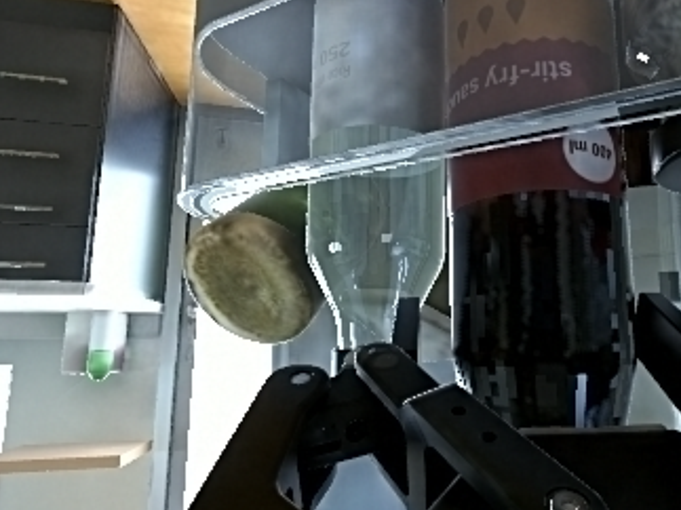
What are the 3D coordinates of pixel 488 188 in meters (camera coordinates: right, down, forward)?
(0.045, -0.019, 0.142)

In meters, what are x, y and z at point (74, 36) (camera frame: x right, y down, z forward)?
(-0.742, -0.640, 1.718)

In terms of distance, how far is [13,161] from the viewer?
164.3cm

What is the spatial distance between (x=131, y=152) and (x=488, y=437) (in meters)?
1.956

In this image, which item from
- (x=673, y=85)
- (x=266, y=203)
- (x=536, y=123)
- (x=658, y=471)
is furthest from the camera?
(x=266, y=203)

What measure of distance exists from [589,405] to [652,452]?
45 mm

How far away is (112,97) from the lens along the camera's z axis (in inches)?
67.96

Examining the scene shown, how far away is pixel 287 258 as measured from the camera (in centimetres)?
19.3

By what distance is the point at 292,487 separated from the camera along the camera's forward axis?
0.309ft

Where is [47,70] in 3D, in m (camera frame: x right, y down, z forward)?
(-0.804, -0.528, 1.696)

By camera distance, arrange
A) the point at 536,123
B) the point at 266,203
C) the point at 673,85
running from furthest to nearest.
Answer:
1. the point at 266,203
2. the point at 536,123
3. the point at 673,85

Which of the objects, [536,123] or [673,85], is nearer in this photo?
[673,85]

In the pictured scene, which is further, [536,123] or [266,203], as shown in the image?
[266,203]

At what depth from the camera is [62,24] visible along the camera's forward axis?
1.748 metres

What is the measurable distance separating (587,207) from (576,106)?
3.1cm

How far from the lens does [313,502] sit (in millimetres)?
108

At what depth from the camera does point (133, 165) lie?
189.9 cm

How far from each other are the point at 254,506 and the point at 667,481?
0.067 meters

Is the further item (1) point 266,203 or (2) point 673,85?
(1) point 266,203

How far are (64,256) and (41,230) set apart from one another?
0.093m

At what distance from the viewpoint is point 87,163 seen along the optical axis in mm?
1645

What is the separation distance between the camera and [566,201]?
130mm
